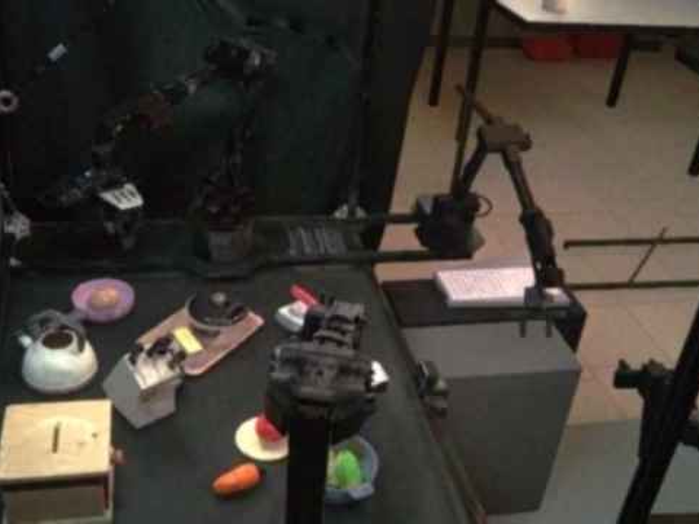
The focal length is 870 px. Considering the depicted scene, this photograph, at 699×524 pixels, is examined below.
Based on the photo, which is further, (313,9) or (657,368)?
(313,9)

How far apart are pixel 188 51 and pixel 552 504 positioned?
5.004ft

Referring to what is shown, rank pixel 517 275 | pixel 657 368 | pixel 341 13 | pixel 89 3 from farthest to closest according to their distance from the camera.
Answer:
pixel 517 275 → pixel 341 13 → pixel 89 3 → pixel 657 368

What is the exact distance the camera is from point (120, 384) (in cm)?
140.2

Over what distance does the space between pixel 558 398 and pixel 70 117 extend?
4.262ft

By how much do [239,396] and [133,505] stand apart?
28.7cm

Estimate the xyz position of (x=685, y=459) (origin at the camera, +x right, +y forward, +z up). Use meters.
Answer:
(0.998, 2.591, -0.587)

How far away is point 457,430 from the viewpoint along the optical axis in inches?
83.29

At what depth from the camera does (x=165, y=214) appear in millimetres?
2025

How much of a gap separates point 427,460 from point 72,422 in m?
0.560

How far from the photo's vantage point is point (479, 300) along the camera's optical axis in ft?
7.410

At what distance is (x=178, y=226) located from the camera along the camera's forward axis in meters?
1.955

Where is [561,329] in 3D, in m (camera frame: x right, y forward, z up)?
(0.561, 2.307, -0.179)

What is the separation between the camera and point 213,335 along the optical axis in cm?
156.8

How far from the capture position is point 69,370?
1.456 meters

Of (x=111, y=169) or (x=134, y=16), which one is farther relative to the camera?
(x=134, y=16)

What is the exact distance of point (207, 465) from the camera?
136.4cm
